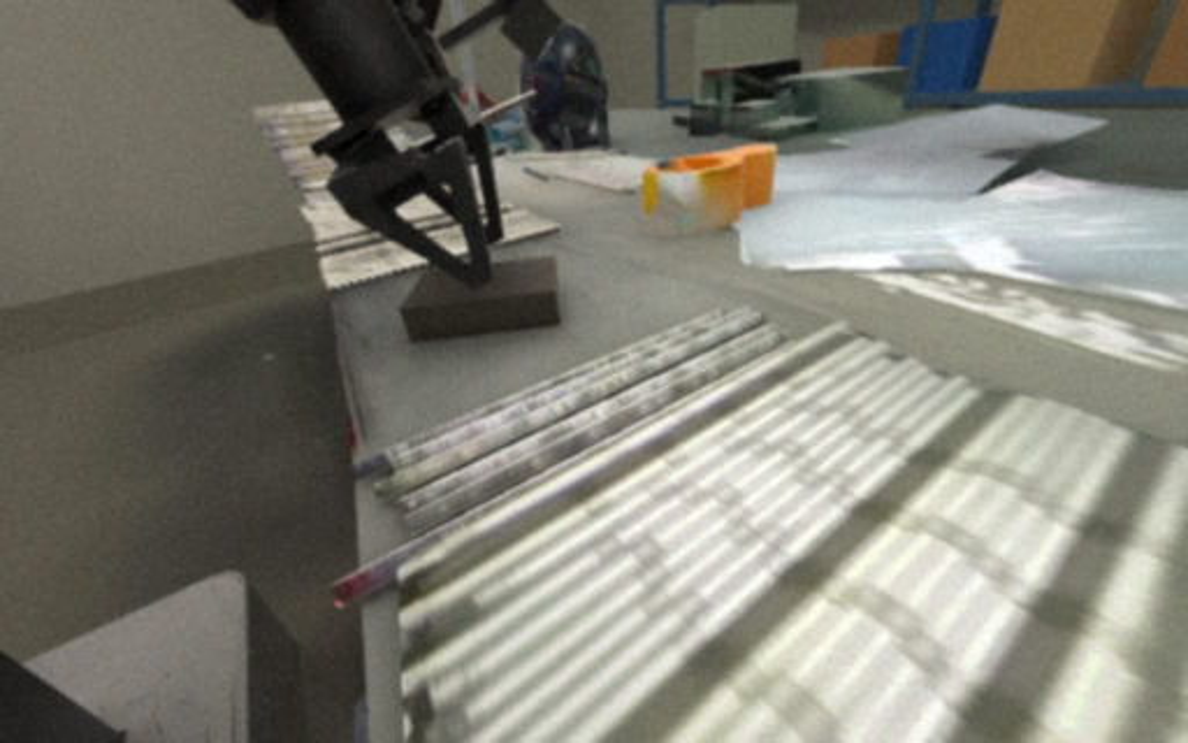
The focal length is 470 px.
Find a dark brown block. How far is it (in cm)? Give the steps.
Location: (530, 296)
Edges: (399, 308), (559, 290)
Span in the image = √((559 − 399)² + (308 − 290)²) = 161 px
Actual span ≈ 10.0 cm
Depth = focal length × actual span / span in the image = 470 × 10.0 / 161 = 29.2 cm
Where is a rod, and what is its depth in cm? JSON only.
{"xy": [530, 444], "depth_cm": 20.1}
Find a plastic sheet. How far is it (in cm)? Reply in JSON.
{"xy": [1107, 221], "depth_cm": 36.7}
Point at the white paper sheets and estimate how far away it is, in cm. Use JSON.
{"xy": [913, 152], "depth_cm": 59.4}
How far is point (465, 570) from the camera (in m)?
0.143
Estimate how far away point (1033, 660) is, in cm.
10.3
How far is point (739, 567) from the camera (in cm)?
13.3
